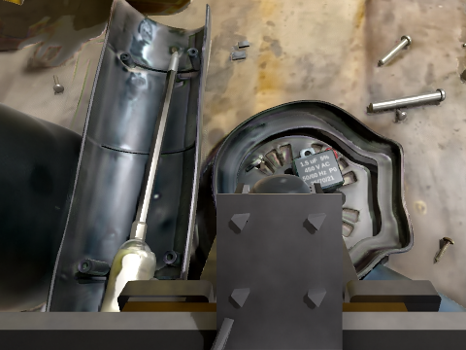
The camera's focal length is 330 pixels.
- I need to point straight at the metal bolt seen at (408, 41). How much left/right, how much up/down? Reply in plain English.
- The lateral and vertical move bringing the gripper in line with the metal bolt seen at (408, 41) is 10.3 cm to the right and 7.9 cm up.
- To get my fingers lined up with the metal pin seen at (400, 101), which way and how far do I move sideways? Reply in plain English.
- The sideways correction needed to align the end effector with the metal pin seen at (400, 101) is 8.9 cm to the right.
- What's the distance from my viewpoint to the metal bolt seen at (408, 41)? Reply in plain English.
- The estimated depth of the metal bolt seen at (408, 41) from the camera is 26.1 cm.
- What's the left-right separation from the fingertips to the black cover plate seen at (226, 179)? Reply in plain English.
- The horizontal offset in the image from the tool tip to the black cover plate is 3.3 cm to the left.
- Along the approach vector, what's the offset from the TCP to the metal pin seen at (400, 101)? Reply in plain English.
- The gripper's remaining advance to be level with the metal pin seen at (400, 101) is 7.1 cm.
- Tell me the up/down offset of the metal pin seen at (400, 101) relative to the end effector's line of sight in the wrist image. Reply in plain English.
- In the tool frame, the up-or-down offset from the tool line to the metal pin seen at (400, 101) is 3.9 cm up.
